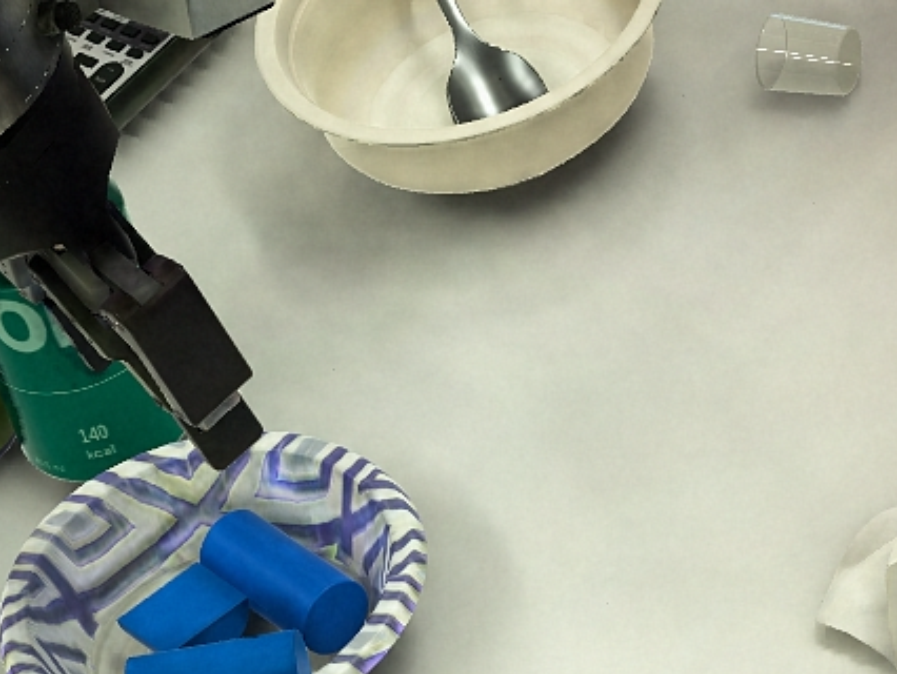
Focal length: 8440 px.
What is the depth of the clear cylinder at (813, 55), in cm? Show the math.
Physical size: about 3.9 cm
Opposite edges: (756, 50), (860, 59)
Size in pixels = sqrt((860 - 756)^2 + (59 - 50)^2) = 104 px
Distance from the camera = focal length * physical size / size in pixels = 8440 * 3.9 / 104 = 316.5 cm
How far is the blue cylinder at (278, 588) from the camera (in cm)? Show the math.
Physical size: about 2.8 cm
Opposite edges: (261, 614), (306, 547)
Size in pixels = sqrt((306 - 261)^2 + (614 - 547)^2) = 81 px
Distance from the camera = focal length * physical size / size in pixels = 8440 * 2.8 / 81 = 291.8 cm
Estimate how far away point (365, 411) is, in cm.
299.3
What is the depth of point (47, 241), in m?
2.728
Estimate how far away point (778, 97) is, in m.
3.058
